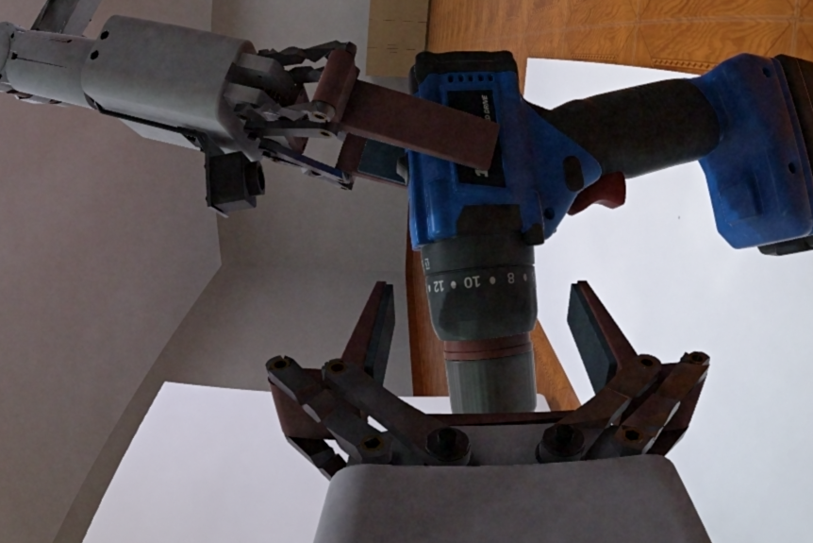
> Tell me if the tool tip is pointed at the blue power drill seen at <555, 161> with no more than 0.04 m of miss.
no
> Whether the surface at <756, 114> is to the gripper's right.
yes
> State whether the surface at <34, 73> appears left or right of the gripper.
left
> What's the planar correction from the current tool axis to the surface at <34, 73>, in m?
left 0.254, then up 0.121
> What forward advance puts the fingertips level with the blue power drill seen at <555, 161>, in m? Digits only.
0.022
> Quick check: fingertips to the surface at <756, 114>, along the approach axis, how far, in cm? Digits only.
4.3
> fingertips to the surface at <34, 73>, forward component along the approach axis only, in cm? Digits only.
1.7
